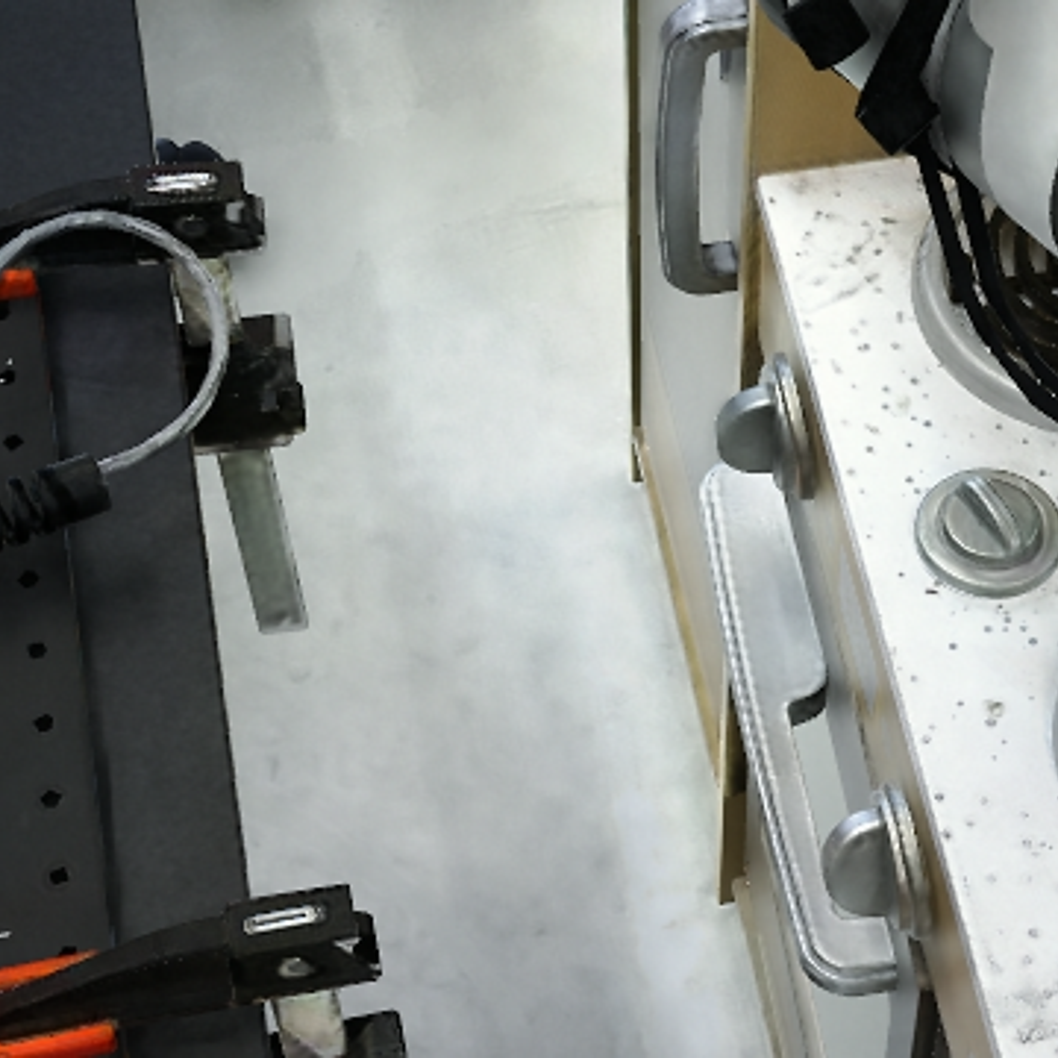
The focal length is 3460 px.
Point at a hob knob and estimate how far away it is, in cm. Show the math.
Location: (1006, 536)
Opposite edges: (940, 520), (1039, 520)
Size in the image = 1039 - 940 = 99 px
True size ~ 3.5 cm
Distance from the camera = focal length * true size / size in the image = 3460 * 3.5 / 99 = 122.3 cm
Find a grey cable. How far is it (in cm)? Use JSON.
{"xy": [27, 239], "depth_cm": 103.0}
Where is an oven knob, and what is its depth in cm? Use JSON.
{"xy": [853, 844], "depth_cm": 119.5}
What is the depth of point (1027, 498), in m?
1.224
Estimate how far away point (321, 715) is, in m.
1.828
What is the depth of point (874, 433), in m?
1.250
